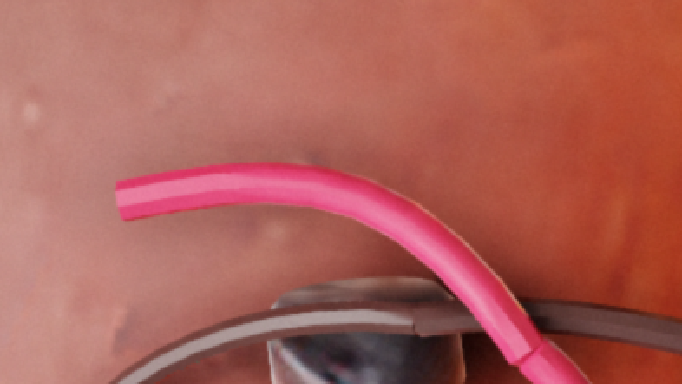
(1) I need to know: is the spot at pixel (622,218) over 93 mm from the camera? Yes or no?
Solution: Yes
(2) What distance is the spot at pixel (465,292) from the camera at? Answer in a sentence.
Solution: From the viewpoint of this photo, the spot at pixel (465,292) is 95 mm away.
(3) Depth reading at the spot at pixel (644,242)? Answer in a sentence.
Solution: The distance from the camera to the spot at pixel (644,242) comes out to 124 mm.
(4) Estimate depth: the spot at pixel (332,223). Answer in a sentence.
Solution: The spot at pixel (332,223) is at a depth of 122 mm.
(5) If I'm looking through this camera, how far away is the spot at pixel (117,131)? Answer in a sentence.
Solution: Measured from the camera, the spot at pixel (117,131) is 121 mm away.
(6) What's the camera depth reading for the spot at pixel (249,376)? Answer in a sentence.
Solution: Seen from the camera, the spot at pixel (249,376) lies at a depth of 121 mm.
(7) How far off is the spot at pixel (245,277) from whoever took this picture? Answer in a sentence.
Solution: From the viewpoint of this photo, the spot at pixel (245,277) is 121 mm away.
